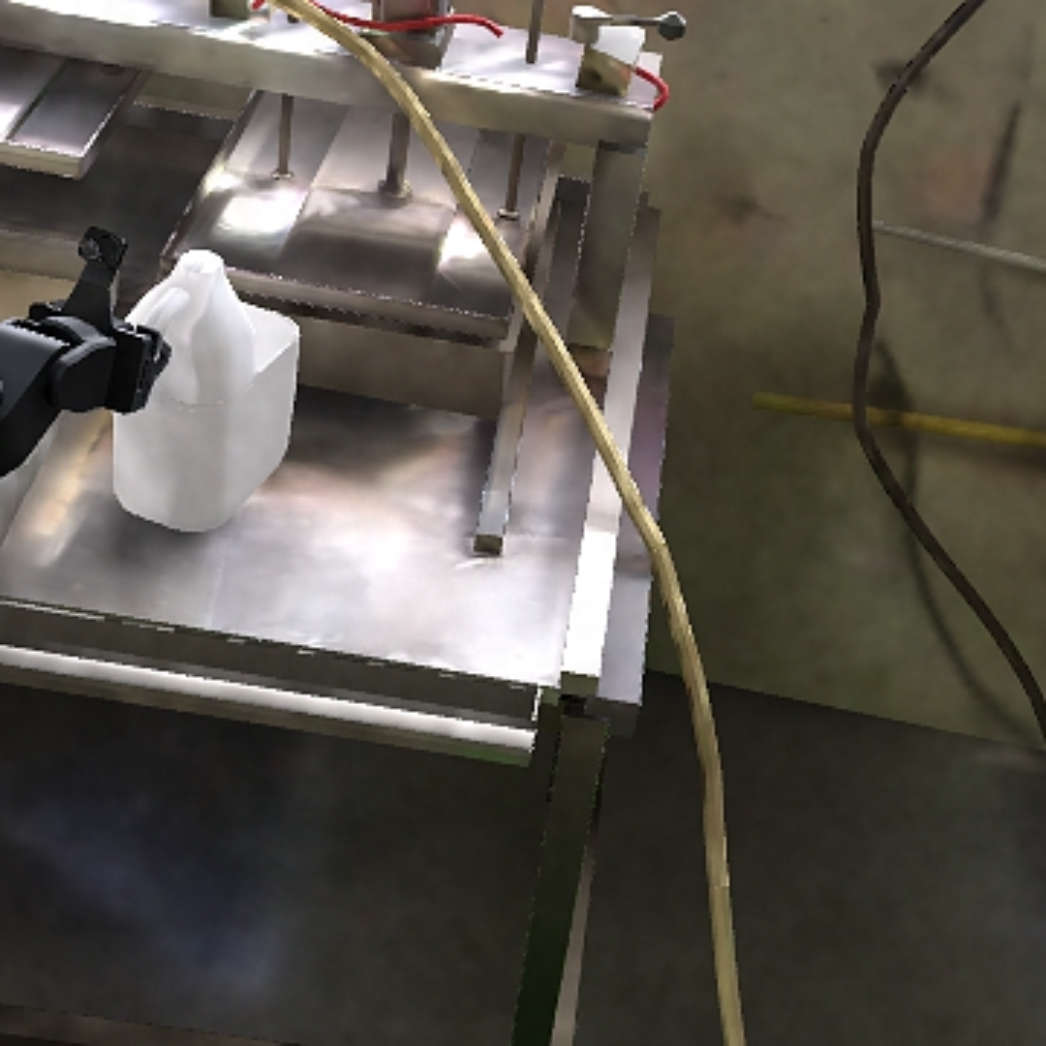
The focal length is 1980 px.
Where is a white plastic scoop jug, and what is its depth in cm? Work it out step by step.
Position in the image: (204, 399)
Endpoints: (189, 531), (221, 262)
Size in pixels = √((221 - 189)² + (531 - 262)²) = 271 px
True size ≈ 24.8 cm
Distance = focal length × true size / size in pixels = 1980 × 24.8 / 271 = 181.2 cm
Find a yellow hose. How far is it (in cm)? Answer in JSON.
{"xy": [454, 175], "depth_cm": 195.4}
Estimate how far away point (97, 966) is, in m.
2.37
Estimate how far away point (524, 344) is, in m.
2.10
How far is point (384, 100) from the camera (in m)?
2.01
